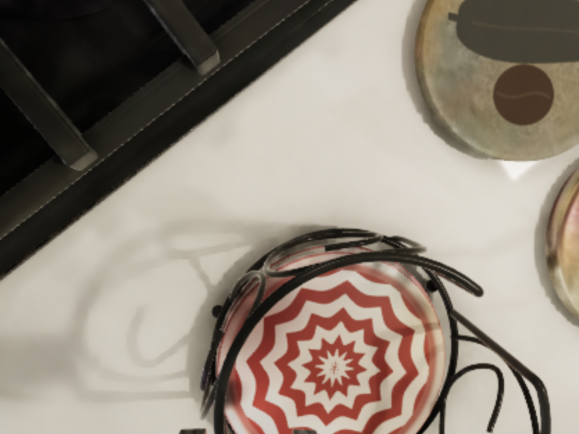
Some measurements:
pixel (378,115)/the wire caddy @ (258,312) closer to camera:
wire caddy @ (258,312)
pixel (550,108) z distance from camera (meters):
0.281
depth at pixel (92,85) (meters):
0.275
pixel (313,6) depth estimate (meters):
0.260
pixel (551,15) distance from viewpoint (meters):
0.276
